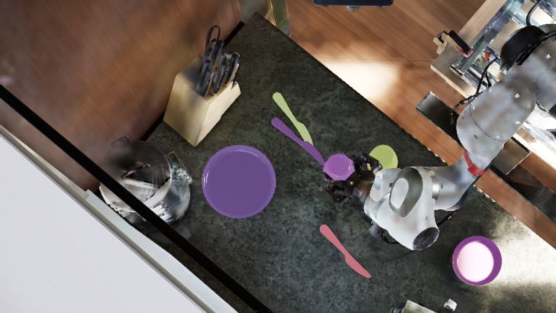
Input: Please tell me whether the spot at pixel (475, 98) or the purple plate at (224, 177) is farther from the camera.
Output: purple plate at (224, 177)
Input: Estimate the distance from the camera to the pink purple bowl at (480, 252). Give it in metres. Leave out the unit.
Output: 3.25
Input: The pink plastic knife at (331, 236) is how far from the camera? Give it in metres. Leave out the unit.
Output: 3.29
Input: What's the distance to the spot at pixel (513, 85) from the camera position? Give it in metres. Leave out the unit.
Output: 2.70
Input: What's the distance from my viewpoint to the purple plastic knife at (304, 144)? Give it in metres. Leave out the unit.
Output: 3.33
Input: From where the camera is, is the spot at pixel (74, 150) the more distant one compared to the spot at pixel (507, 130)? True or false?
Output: false
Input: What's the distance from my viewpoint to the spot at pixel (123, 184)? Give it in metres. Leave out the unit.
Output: 3.00
